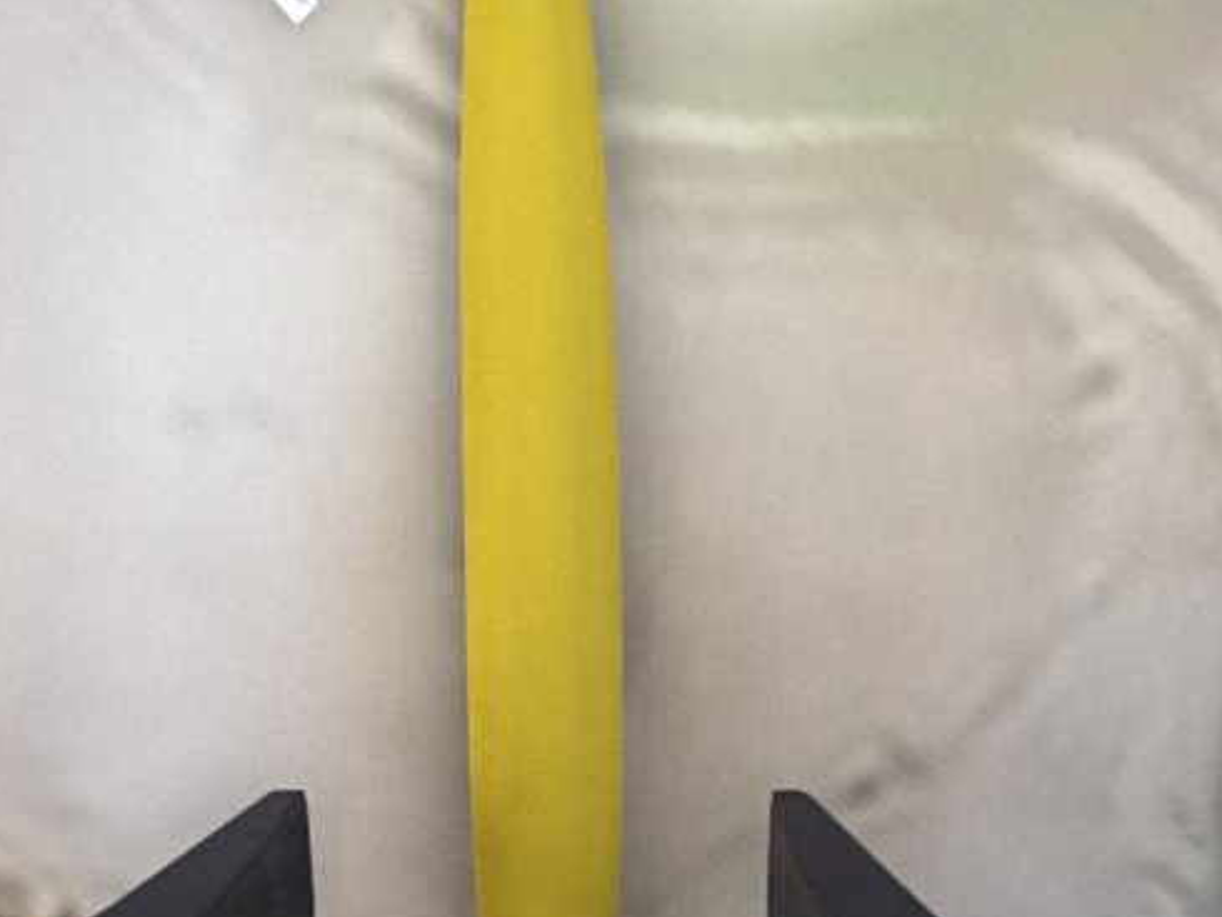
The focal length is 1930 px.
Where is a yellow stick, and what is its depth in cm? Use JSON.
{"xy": [553, 915], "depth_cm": 15.6}
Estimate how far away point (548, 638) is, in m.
0.15
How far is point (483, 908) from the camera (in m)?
0.16
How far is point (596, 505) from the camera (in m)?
0.15
